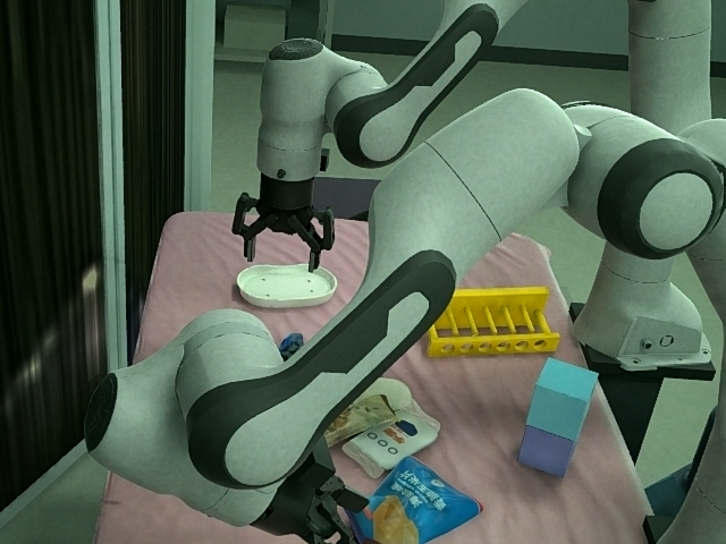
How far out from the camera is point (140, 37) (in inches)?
80.46

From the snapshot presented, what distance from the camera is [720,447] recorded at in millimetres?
1102

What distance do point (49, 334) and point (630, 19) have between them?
4.227 feet

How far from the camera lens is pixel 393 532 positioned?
1211mm

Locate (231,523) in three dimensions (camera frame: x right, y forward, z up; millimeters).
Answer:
(-121, 917, -232)

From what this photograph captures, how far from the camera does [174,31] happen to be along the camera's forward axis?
7.537ft

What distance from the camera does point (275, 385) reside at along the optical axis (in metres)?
0.77

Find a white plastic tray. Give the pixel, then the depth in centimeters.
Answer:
[258,292], 166.1 centimeters

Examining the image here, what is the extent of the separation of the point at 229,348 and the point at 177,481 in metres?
0.13

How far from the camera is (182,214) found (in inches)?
73.82

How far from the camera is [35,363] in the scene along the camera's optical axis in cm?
201.0

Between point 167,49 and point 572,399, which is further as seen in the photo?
point 167,49

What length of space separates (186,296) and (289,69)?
0.52 meters

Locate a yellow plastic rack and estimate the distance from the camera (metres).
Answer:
[523,312], 1.623 metres

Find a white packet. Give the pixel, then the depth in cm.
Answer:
(410, 440), 138.2 cm

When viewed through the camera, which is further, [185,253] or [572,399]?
[185,253]

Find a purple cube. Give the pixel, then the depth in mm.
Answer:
(535,453), 1362 mm

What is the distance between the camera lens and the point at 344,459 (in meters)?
1.35

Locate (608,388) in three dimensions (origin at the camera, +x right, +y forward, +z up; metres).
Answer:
(0.400, 1.620, -0.190)

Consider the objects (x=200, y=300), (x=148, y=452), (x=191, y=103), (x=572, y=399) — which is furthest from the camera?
(x=191, y=103)

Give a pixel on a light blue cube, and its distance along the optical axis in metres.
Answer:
[563, 388], 1.310 metres

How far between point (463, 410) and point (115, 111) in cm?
95.8
